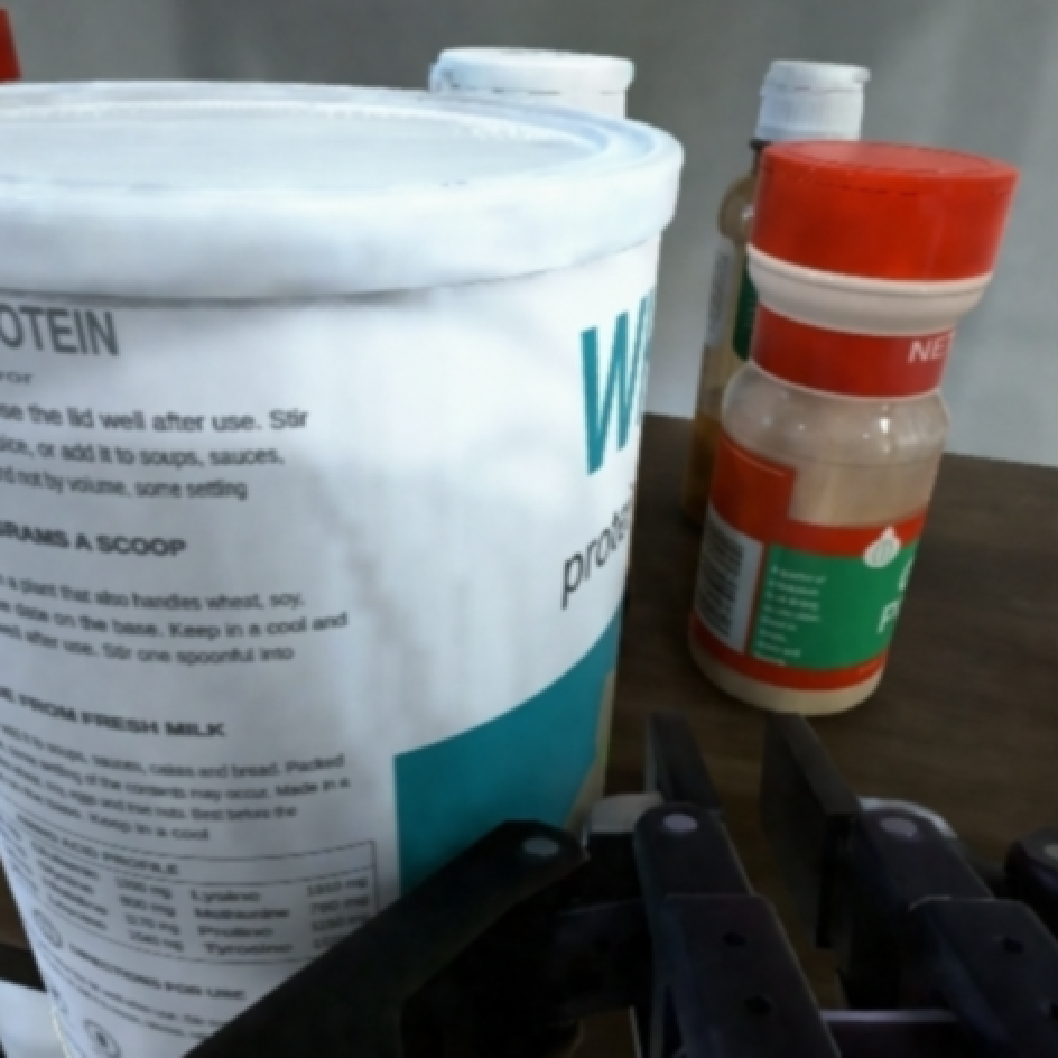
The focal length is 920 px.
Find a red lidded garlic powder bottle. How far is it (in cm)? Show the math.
Position in the image: (805, 606)
Opposite edges: (715, 465), (929, 499)
Size in the image = √((929 − 715)² + (499 − 465)²) = 217 px
Physical size ≈ 4.9 cm
Depth = focal length × physical size / size in the image = 920 × 4.9 / 217 = 20.8 cm
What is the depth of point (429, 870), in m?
0.116
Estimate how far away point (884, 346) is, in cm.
19.0
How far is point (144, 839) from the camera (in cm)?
10.5
